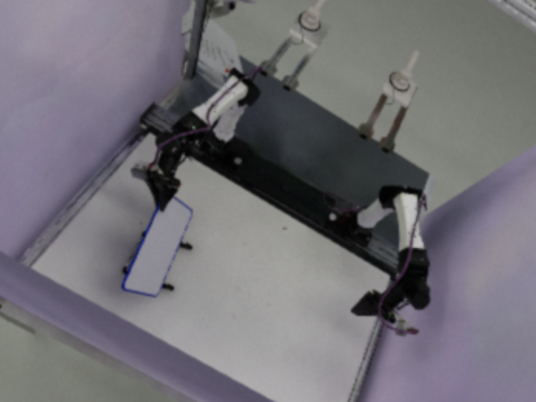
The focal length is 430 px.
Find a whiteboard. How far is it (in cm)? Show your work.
Position in the image: (139, 274)
Edges: (138, 294), (179, 200)
Apparent span = √((179 - 138)² + (294 - 200)²) = 103 px
Physical span ≈ 30.0 cm
Distance = focal length · physical span / apparent span = 430 · 30.0 / 103 = 125.2 cm
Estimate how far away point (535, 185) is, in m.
1.27
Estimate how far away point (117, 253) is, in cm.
141.9
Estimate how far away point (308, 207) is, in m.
1.75
